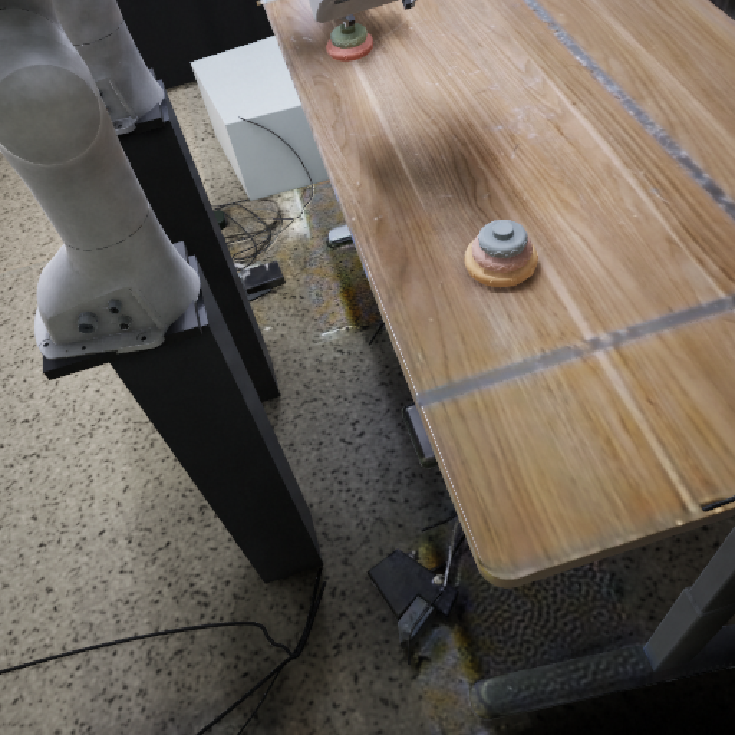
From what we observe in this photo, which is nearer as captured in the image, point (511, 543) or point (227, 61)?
point (511, 543)

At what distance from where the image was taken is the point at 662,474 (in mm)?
715

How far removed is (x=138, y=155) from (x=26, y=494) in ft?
3.384

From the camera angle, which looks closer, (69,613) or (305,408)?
(69,613)

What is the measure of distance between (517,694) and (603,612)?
25.9 cm

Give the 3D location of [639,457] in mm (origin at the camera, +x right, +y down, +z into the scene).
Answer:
(283, 93, 729)

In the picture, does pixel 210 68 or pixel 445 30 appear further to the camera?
pixel 210 68

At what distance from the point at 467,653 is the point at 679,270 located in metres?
0.944

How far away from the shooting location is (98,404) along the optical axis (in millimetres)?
1978

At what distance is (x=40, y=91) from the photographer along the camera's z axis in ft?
1.951

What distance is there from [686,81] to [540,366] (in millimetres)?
610

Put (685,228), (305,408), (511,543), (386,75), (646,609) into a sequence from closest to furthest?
(511,543) → (685,228) → (386,75) → (646,609) → (305,408)

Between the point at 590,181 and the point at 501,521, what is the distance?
53.6cm

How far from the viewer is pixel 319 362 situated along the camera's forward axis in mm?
1966

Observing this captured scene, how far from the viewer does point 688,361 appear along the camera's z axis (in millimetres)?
791

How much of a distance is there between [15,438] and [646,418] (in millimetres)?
1752

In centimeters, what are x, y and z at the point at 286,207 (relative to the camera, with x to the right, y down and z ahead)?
(-27.6, -54.5, 238.2)

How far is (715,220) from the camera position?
2.999 feet

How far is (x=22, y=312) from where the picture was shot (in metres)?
2.241

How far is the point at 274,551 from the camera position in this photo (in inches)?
58.62

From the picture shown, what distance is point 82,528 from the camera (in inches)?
68.80

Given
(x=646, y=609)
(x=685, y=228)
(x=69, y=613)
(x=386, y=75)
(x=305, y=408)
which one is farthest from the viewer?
(x=305, y=408)

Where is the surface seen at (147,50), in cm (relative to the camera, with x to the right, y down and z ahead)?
(-86.8, -124.7, 275.6)
